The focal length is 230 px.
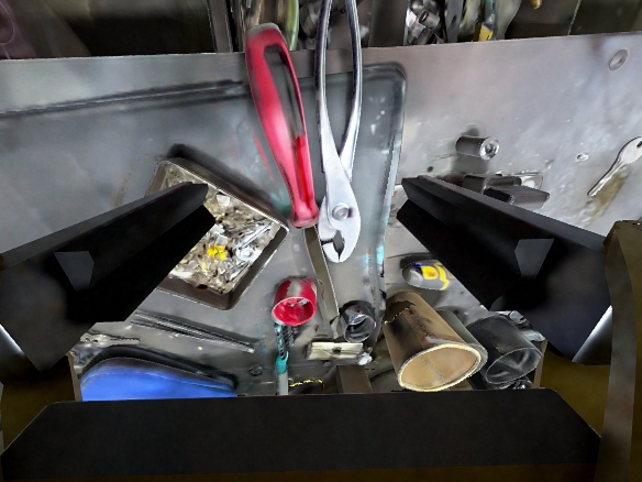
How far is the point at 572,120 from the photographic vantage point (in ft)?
0.664

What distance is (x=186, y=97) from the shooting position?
0.469 ft

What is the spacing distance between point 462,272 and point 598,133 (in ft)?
0.847

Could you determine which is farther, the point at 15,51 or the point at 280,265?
the point at 15,51

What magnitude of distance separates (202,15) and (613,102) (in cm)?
116.6

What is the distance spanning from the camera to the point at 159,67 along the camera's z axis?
0.457ft

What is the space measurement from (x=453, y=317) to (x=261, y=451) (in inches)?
12.75

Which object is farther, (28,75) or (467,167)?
(467,167)

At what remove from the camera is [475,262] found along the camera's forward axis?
0.069m

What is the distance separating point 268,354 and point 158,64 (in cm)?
28.9

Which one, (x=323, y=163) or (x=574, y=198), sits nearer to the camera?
(x=323, y=163)

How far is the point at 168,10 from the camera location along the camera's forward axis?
0.812 meters

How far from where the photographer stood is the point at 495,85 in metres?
0.179

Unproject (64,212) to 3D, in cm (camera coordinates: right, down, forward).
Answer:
(-19.6, -2.1, 16.5)

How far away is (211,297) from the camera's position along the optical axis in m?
0.204

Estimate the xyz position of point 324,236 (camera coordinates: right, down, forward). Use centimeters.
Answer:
(0.2, -0.4, 20.4)

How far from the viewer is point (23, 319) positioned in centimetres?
4.0
